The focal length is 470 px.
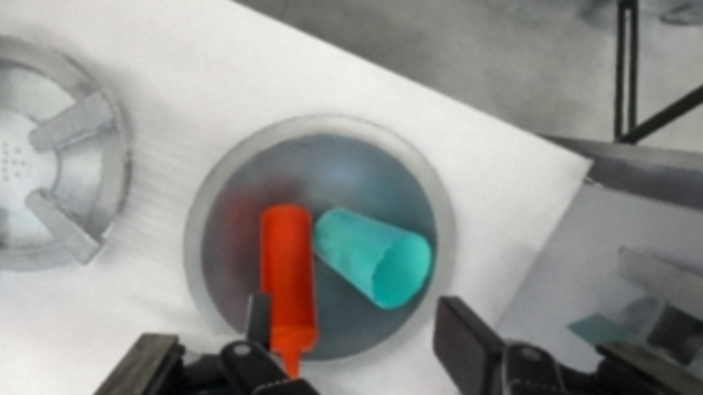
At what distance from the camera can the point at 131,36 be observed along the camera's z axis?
241mm

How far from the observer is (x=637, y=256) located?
225 mm

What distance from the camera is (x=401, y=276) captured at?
1.019 feet

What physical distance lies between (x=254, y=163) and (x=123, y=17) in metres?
0.107

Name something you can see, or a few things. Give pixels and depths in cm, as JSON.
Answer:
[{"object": "turquoise cup", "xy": [399, 252], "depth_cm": 31.5}, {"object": "red squeeze bottle", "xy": [291, 303], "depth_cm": 27.6}]

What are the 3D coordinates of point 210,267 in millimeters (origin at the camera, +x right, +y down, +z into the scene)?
(-94, 46, 284)

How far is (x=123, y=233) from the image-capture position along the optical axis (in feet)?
0.846

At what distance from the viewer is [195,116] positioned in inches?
10.03

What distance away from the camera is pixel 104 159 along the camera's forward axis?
0.238 metres

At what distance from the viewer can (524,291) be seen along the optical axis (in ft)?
1.015

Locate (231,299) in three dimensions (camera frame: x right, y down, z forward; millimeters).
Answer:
(-84, 70, 297)

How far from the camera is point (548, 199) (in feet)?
1.001

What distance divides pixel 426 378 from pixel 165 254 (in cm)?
18.8
